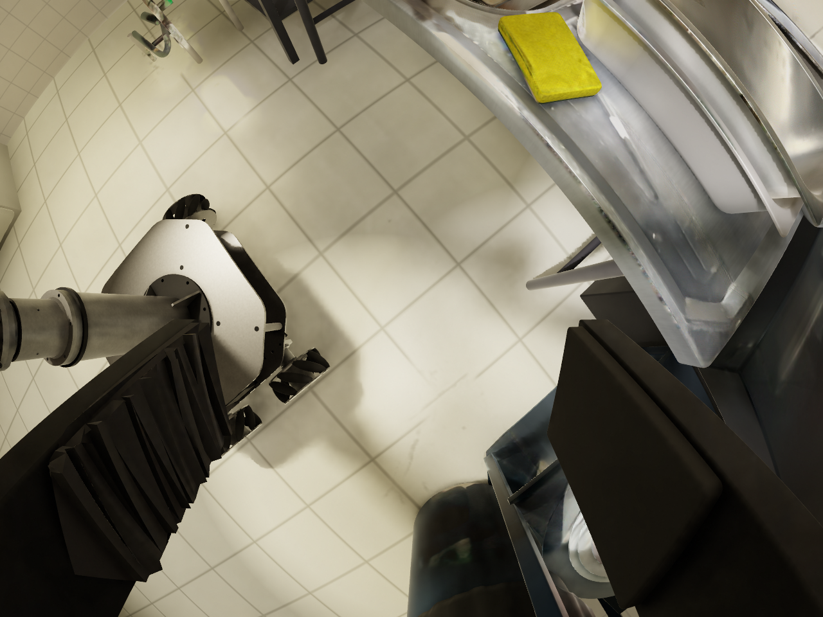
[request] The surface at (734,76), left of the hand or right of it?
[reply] Right
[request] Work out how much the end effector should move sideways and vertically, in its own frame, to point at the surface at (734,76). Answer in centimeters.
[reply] Right: 26.0 cm, up: 14.9 cm
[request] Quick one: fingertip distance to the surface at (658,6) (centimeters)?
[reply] 36.4 cm
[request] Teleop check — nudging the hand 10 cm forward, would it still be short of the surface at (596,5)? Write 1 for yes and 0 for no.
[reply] 1
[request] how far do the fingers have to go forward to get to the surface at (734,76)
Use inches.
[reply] 6.7 in
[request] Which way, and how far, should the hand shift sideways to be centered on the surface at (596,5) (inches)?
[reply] Right: 7.2 in
